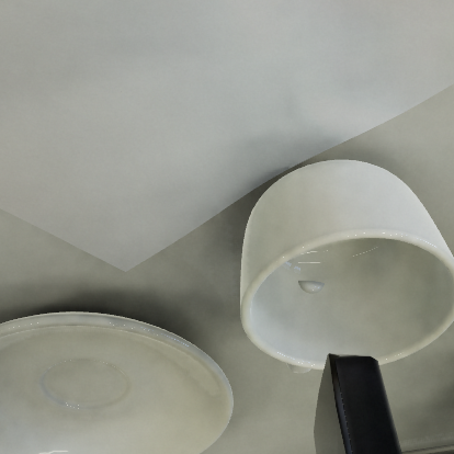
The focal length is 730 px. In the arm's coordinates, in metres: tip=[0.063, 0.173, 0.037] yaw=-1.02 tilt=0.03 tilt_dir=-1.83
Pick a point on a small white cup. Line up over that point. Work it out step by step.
Small white cup: pixel (359, 227)
Spot straight below the gripper: (137, 10)
Offset right in the picture ≈ 0.056 m
Offset up in the picture ≈ -0.037 m
Picture right, in the arm's axes = (cos(yaw), sin(yaw)) = (cos(-1.02), sin(-1.02)) = (0.523, -0.852)
Picture up, in the arm's axes = (-sin(yaw), cos(yaw)) = (0.852, 0.523)
Move = offset right × picture right + offset up × picture up = 0.056 × (0.523, -0.852) + (-0.037) × (0.852, 0.523) = (-0.002, -0.067) m
Goal = tip + move = (0.063, 0.173) + (-0.002, -0.067) = (0.061, 0.106) m
Length of the move = √((-0.002)² + (-0.067)²) = 0.067 m
Lined up already (within 0.02 m)? 0.067 ≥ 0.02, so no
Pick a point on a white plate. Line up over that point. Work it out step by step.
White plate: pixel (131, 392)
Spot straight below the gripper: (137, 10)
Offset right in the picture ≈ -0.013 m
Offset up in the picture ≈ -0.172 m
Picture right, in the arm's axes = (cos(yaw), sin(yaw)) = (cos(-1.02), sin(-1.02)) = (0.523, -0.852)
Picture up, in the arm's axes = (-sin(yaw), cos(yaw)) = (0.852, 0.523)
Move = offset right × picture right + offset up × picture up = -0.013 × (0.523, -0.852) + (-0.172) × (0.852, 0.523) = (-0.153, -0.079) m
Goal = tip + move = (0.063, 0.173) + (-0.153, -0.079) = (-0.090, 0.094) m
Length of the move = √((-0.153)² + (-0.079)²) = 0.172 m
Lined up already (within 0.02 m)? 0.172 ≥ 0.02, so no
